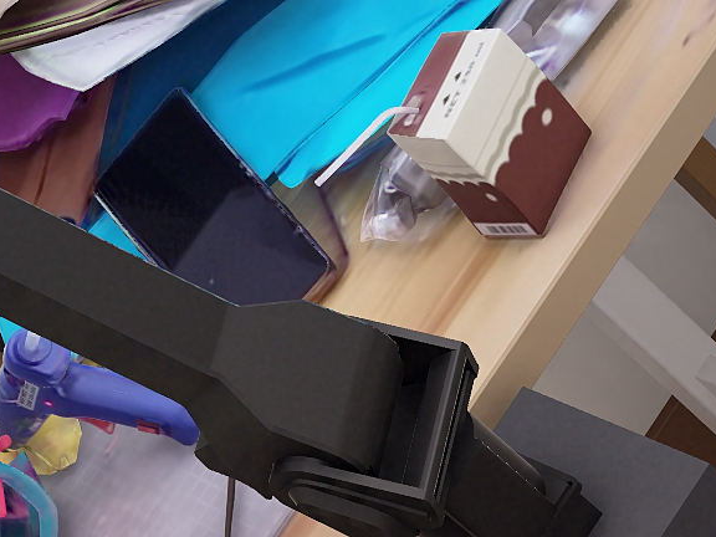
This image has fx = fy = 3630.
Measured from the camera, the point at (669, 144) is 1.8m away.
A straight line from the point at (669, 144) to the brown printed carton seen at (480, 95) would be 0.1m long.
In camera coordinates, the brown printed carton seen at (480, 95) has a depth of 1.7m.
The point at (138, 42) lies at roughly 1.9m from the camera.
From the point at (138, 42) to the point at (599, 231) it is 0.3m.
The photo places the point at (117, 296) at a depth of 1.5m.
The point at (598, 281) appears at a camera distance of 1.8m.
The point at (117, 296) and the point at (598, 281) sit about 0.3m from each other.
